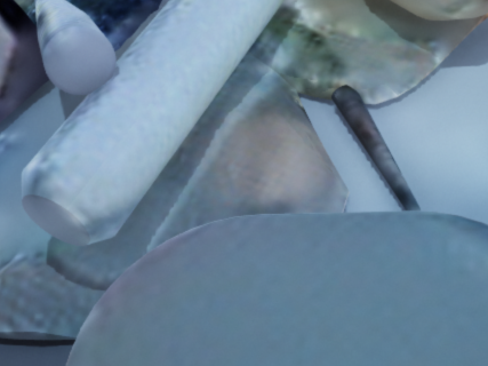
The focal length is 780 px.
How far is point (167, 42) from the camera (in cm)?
17.7
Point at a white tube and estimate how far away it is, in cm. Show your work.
Location: (157, 89)
Edges: (123, 52), (199, 118)
Size in pixels = √((199 − 123)² + (118 − 52)²) = 101 px
Physical size ≈ 2.3 cm
Depth = focal length × physical size / size in pixels = 780 × 2.3 / 101 = 17.8 cm
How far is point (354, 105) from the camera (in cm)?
19.4
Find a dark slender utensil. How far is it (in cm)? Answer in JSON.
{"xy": [357, 120], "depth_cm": 19.1}
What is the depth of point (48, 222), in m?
0.16
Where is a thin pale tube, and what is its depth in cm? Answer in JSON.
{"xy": [44, 2], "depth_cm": 20.0}
